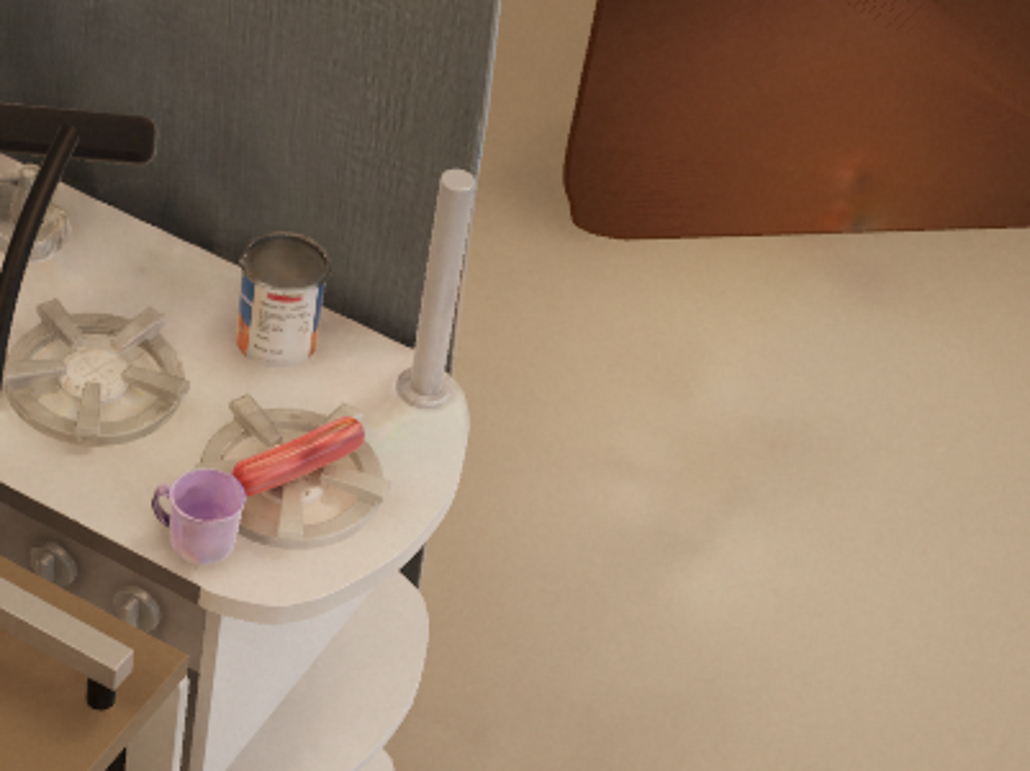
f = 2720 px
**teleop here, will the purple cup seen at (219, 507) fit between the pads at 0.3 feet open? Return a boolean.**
True

